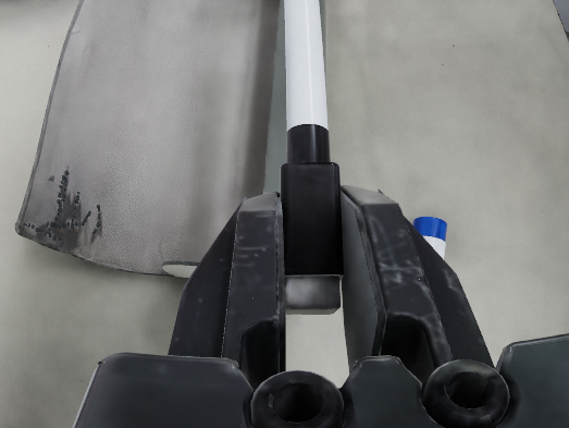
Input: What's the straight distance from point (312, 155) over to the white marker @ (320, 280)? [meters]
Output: about 0.026 m
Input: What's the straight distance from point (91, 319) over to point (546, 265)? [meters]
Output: about 0.180 m
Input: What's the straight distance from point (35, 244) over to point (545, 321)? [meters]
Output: about 0.214 m
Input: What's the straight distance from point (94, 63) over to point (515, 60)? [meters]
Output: about 0.185 m
